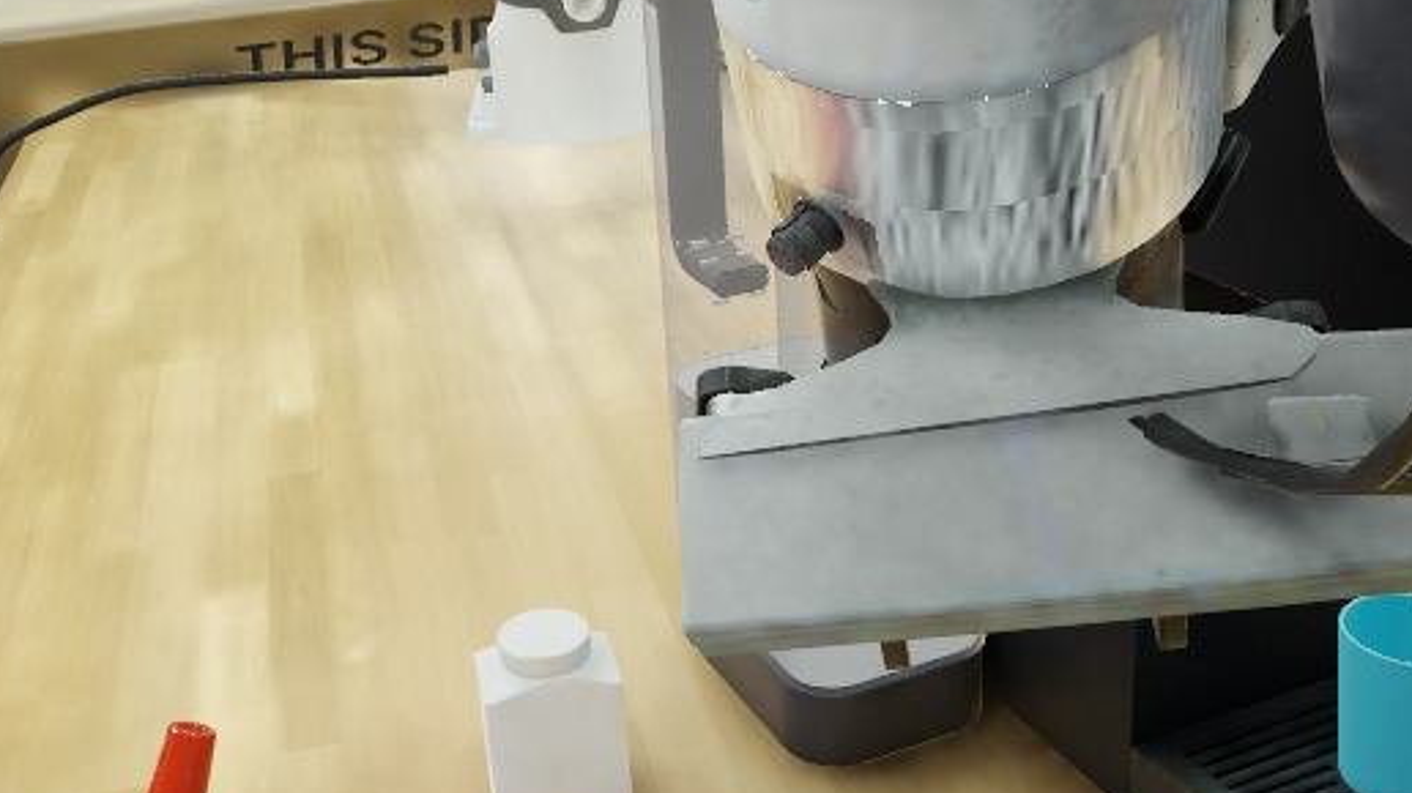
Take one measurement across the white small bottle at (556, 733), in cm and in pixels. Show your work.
Actual size: about 4.7 cm
Opposite edges: (484, 744), (626, 724)
Apparent size = sqrt((626 - 484)^2 + (744 - 724)^2) = 143 px
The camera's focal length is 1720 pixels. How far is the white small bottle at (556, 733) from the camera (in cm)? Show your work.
Depth = focal length * actual size / apparent size = 1720 * 4.7 / 143 = 56.5 cm
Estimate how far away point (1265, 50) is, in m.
0.315
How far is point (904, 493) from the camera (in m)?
0.277
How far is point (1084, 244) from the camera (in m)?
0.291
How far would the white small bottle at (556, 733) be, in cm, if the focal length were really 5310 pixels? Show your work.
Depth = focal length * actual size / apparent size = 5310 * 4.7 / 143 = 174.5 cm
